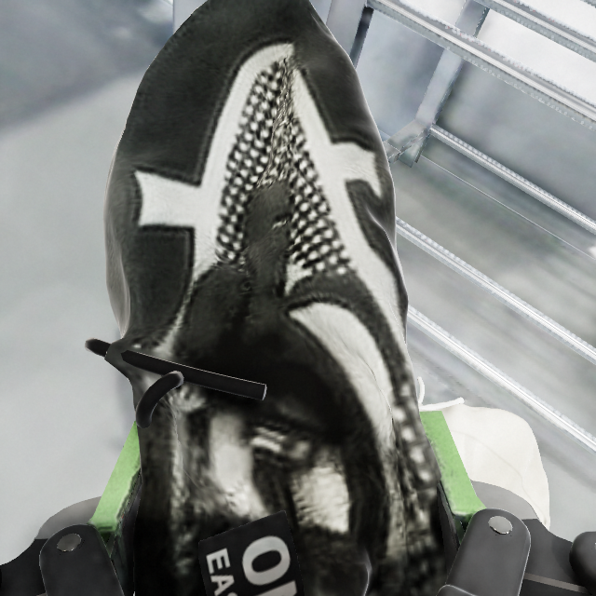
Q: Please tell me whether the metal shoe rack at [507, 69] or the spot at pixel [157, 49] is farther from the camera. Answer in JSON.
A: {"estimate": "spot at pixel [157, 49]"}
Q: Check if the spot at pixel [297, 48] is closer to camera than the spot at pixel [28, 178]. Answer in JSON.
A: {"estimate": true}
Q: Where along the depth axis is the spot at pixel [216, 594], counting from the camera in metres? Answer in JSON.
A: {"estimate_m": 0.090}
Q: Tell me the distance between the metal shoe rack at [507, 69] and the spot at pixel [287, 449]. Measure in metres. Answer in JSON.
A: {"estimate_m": 0.183}
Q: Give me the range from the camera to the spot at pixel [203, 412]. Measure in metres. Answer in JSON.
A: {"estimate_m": 0.136}
